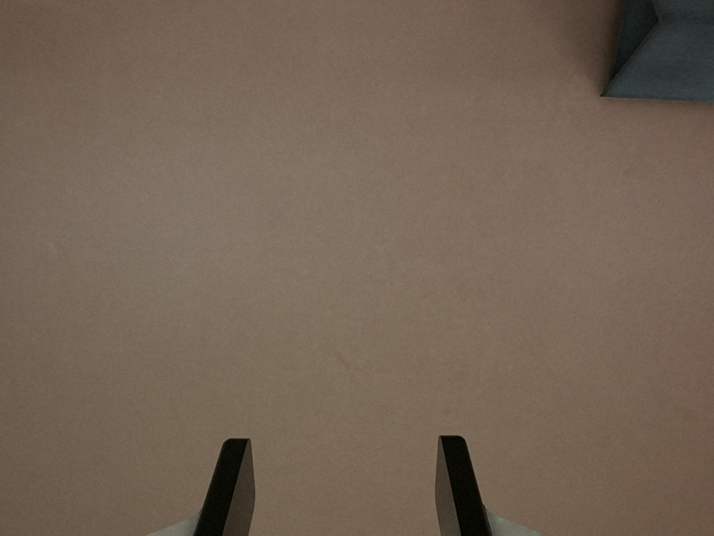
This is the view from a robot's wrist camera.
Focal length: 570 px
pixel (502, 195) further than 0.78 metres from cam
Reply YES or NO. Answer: NO.
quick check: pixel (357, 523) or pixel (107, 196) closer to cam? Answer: Pixel (107, 196).
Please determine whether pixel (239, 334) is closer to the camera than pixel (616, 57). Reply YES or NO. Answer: NO.
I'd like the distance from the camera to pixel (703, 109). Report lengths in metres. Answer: ~0.365 metres.
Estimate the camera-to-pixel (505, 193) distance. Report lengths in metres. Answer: ~0.391 metres.
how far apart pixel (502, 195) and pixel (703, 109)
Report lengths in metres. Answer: ~0.137 metres.
